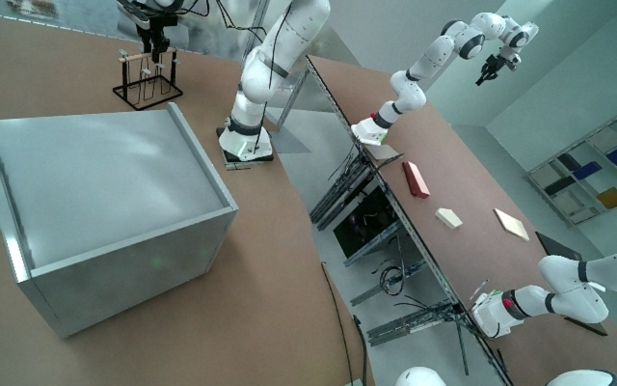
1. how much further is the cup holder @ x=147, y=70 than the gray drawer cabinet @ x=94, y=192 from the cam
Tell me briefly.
Depth difference is 19.0 inches.
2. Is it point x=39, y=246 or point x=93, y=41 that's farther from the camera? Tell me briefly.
Point x=93, y=41 is further away.
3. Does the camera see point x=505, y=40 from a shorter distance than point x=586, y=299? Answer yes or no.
no
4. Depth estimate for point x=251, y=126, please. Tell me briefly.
Maybe 41.9 inches.
